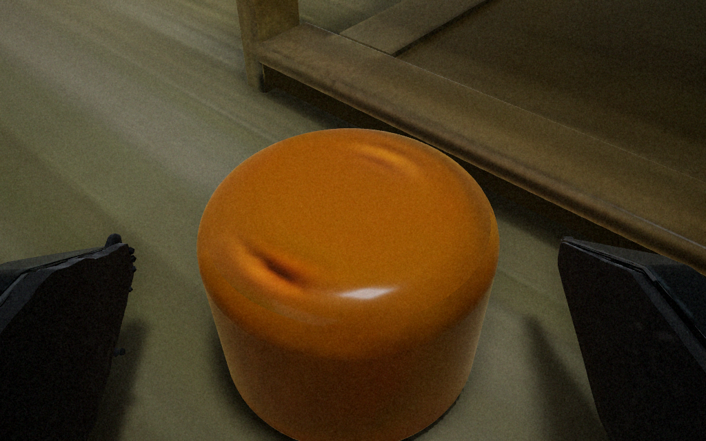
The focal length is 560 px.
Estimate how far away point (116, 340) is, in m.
0.098
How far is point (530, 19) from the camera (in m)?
0.192
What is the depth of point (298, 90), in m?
0.178
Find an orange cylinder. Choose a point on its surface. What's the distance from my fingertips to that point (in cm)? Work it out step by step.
Where the fingertips would meet: pixel (340, 251), depth ≈ 10.7 cm
Orange cylinder: pixel (299, 412), depth ≈ 9.2 cm
Ahead = object depth - fingertip depth = 9.2 - 10.7 = -1.5 cm
Right of the fingertips ≈ -0.6 cm
Down from the fingertips ≈ 2.6 cm
Total distance = √(ahead² + right² + down²) = √((-1.5)² + (-0.6)² + 2.6²) = 3.1 cm
